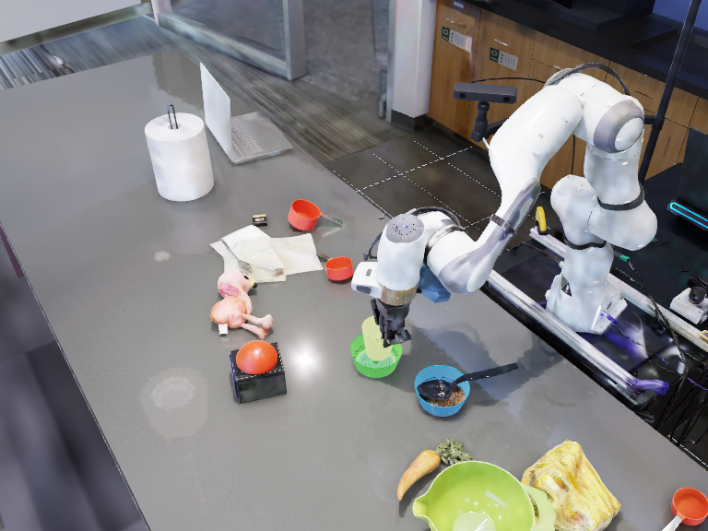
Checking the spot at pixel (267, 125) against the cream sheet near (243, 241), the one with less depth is the cream sheet near (243, 241).
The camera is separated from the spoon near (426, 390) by 1.47 m.
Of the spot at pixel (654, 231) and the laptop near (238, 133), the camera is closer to the spot at pixel (654, 231).
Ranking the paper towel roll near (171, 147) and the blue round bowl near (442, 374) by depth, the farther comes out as the paper towel roll.
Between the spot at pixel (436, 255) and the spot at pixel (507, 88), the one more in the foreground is the spot at pixel (436, 255).
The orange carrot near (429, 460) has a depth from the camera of 1.31 m.
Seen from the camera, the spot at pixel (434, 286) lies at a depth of 1.37 m.
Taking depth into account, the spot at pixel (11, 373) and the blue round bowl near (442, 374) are 2.03 m apart.
